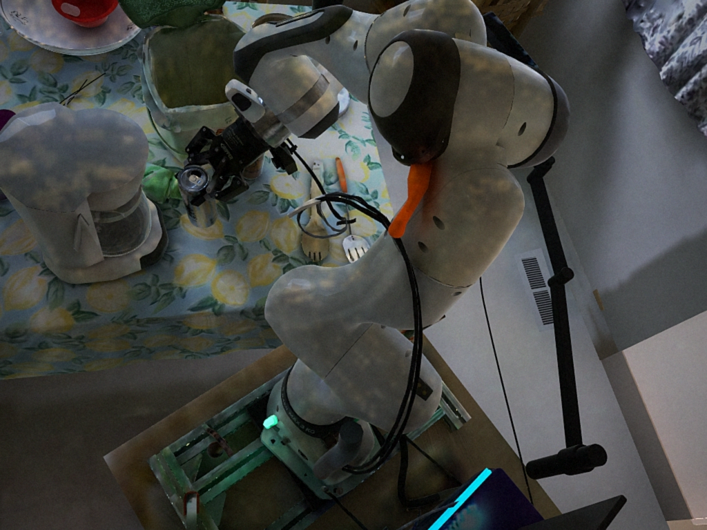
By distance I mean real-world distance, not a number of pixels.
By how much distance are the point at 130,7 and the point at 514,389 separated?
171.4cm

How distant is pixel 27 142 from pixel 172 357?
624 mm

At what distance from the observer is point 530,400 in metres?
2.099

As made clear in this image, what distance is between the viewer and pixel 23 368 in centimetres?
122.3

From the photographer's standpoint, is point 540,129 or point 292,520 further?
point 292,520

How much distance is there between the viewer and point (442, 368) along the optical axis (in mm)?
1165

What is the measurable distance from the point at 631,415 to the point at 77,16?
218.6 cm

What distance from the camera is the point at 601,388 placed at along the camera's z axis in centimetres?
219.4

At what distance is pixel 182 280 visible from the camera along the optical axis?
118.3cm

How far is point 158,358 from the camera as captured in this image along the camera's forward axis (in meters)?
1.351

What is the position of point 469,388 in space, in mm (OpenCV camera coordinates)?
(415, 445, 2060)

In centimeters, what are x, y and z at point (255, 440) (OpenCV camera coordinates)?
(-16.8, 29.9, 97.8)

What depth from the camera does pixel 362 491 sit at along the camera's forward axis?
1020 millimetres

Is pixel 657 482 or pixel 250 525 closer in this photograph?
pixel 250 525

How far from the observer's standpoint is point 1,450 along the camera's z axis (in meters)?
1.626

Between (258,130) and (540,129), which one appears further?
(258,130)

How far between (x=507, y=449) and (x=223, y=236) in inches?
28.87
